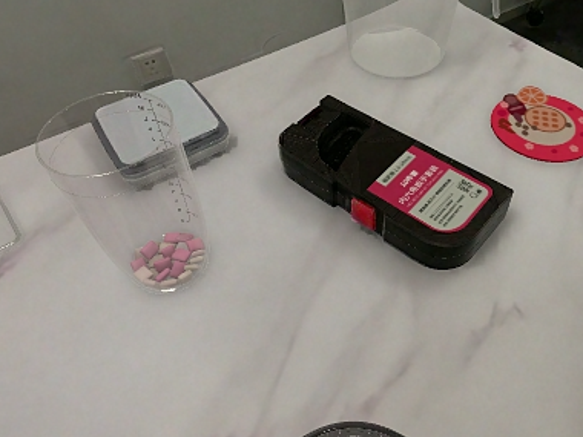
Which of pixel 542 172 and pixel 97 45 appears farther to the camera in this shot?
pixel 97 45

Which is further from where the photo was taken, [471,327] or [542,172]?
[542,172]

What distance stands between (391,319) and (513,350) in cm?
9.5

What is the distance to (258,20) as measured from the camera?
1396 mm

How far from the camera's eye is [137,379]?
38.2 cm

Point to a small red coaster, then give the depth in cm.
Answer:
(545, 137), 49.7 cm

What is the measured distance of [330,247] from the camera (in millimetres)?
439

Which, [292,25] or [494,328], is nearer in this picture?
[494,328]

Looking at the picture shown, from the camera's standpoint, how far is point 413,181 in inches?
16.90

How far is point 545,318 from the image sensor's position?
373mm

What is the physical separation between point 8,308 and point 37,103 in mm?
978

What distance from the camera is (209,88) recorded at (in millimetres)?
610

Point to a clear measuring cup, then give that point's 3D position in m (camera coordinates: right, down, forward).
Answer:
[129, 203], at (-0.101, -0.010, 0.323)

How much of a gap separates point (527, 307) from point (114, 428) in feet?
1.060

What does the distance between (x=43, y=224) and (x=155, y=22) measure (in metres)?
0.927

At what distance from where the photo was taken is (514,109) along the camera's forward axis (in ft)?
1.737

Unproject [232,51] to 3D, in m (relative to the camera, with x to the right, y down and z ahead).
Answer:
(-0.164, -0.489, 1.422)

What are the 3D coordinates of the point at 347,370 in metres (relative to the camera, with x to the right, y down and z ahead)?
(0.044, 0.113, 0.367)

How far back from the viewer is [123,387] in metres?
0.380
